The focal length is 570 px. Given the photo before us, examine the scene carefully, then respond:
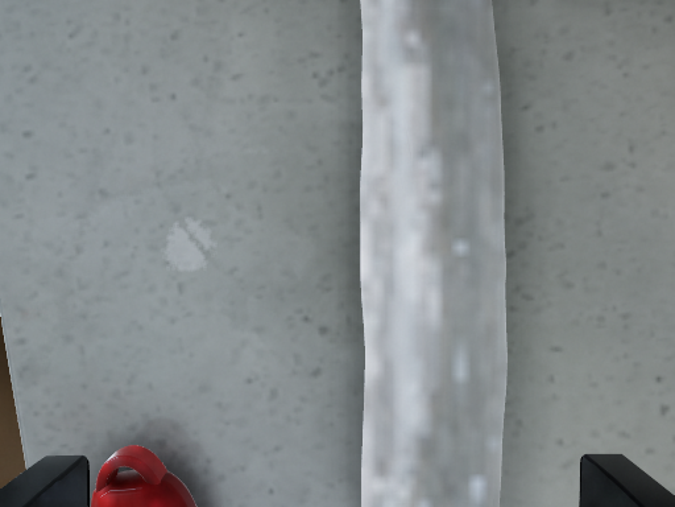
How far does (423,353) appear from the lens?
16.0cm

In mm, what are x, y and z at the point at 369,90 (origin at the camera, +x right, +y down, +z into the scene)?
(10, -50, 175)

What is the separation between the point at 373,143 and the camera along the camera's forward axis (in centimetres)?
17.4

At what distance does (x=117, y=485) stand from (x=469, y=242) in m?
0.142

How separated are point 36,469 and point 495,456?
4.88 inches

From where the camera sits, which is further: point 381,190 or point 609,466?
point 381,190

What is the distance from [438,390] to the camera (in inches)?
6.26

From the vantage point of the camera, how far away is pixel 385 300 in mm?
170

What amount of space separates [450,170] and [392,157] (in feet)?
0.059

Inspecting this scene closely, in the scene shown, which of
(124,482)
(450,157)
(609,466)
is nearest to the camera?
(609,466)

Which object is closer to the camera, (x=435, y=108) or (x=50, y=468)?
(x=50, y=468)

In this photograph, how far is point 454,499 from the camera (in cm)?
16.2

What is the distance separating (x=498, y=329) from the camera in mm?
166

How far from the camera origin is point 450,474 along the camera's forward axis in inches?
6.32

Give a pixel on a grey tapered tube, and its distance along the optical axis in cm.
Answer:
(440,151), 15.9 cm

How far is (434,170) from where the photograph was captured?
6.27 inches

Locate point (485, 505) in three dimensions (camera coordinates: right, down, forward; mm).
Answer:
(43, 73, 166)

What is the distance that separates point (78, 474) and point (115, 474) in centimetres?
11.8
